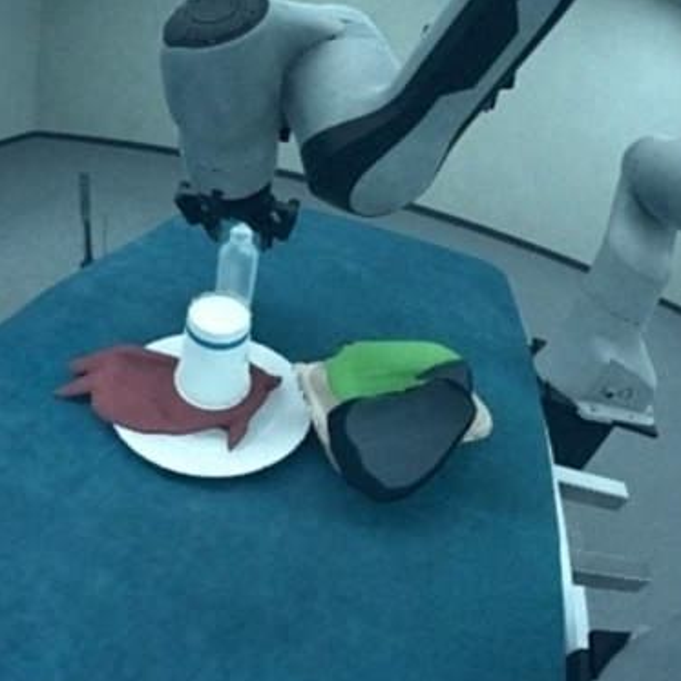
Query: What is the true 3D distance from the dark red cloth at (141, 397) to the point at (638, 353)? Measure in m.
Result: 0.625
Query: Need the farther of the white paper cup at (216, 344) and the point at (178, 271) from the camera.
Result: point at (178, 271)
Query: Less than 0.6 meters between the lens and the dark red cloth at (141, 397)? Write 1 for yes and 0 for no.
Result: 1
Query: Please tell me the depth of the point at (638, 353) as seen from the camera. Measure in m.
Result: 0.548
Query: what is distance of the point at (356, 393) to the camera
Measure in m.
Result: 0.384
